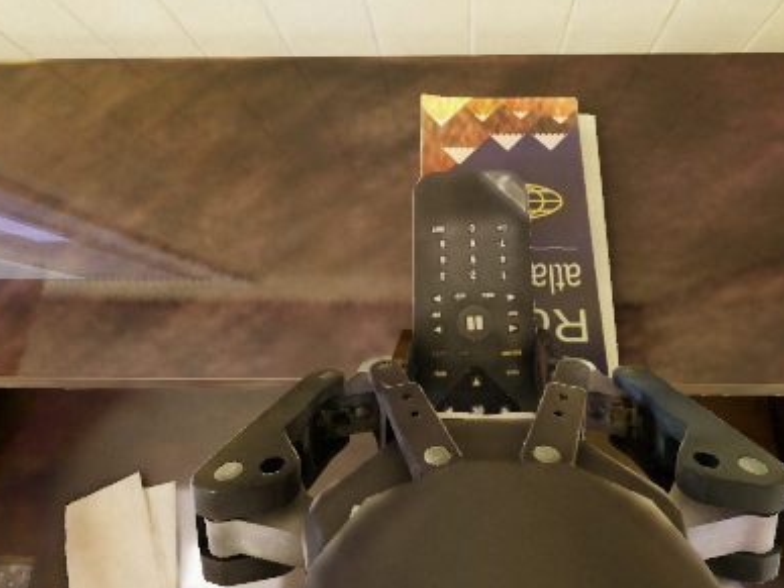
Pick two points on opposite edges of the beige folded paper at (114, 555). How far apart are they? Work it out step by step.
Real span ≈ 11.6 cm
Edges: (66, 558), (175, 553)
Span in pixels = sqrt((175 - 66)^2 + (558 - 553)^2) = 109 px
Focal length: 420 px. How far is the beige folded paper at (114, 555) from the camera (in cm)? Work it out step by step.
Distance from the camera = focal length * real span / span in pixels = 420 * 11.6 / 109 = 44.7 cm
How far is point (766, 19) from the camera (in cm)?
34.9
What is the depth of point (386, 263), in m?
0.306
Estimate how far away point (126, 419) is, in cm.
51.9
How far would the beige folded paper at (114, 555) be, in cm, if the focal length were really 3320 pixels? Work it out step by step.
Distance from the camera = focal length * real span / span in pixels = 3320 * 11.6 / 109 = 353.3 cm
